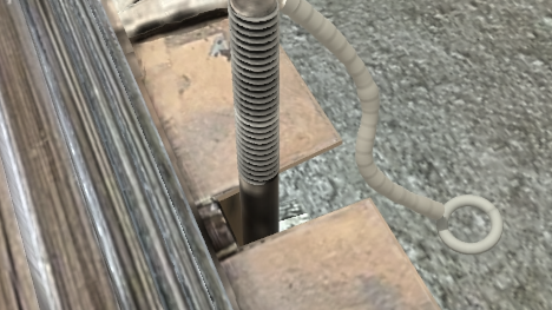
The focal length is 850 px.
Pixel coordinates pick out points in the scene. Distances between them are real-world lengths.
The direct distance between the spot at (x=98, y=243) and the spot at (x=389, y=182) works out to 22cm.
Between the spot at (x=389, y=182) and the threaded rod at (x=253, y=33), the lens is nearest to the threaded rod at (x=253, y=33).
The estimated depth of the spot at (x=13, y=195) from the camera is 17cm.
The estimated depth of the spot at (x=192, y=308) from the camera is 19cm.
